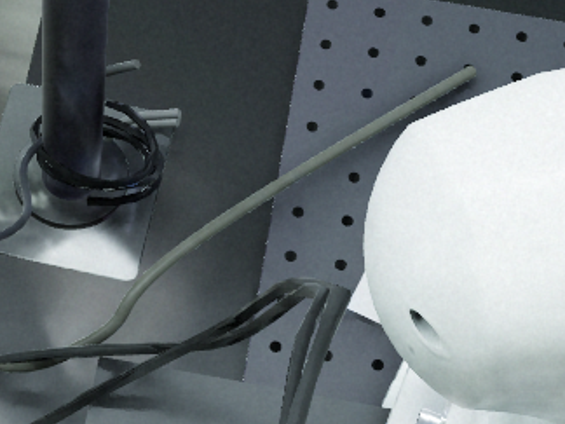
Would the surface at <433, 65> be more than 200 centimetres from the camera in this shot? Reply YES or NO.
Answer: NO
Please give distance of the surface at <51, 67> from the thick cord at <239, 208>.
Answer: approximately 12.5 centimetres
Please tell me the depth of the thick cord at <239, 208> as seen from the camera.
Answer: approximately 114.5 centimetres
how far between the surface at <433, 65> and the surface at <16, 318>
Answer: approximately 26.0 centimetres
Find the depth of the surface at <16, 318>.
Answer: approximately 116.4 centimetres
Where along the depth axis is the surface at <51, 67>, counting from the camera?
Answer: approximately 108.3 centimetres
